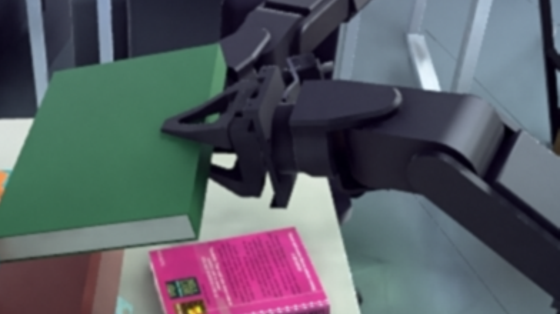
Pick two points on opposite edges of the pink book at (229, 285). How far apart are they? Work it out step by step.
Real size ≈ 24.2 cm
Edges: (158, 299), (315, 270)
Size in pixels = √((315 - 158)² + (299 - 270)²) = 160 px
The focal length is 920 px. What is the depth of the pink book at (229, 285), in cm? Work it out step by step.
Depth = focal length × real size / size in pixels = 920 × 24.2 / 160 = 139.2 cm
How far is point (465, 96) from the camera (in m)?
0.674
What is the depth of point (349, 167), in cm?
73.4
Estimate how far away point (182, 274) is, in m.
1.373
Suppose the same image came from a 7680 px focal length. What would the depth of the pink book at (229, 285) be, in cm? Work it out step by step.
Depth = focal length × real size / size in pixels = 7680 × 24.2 / 160 = 1161.6 cm
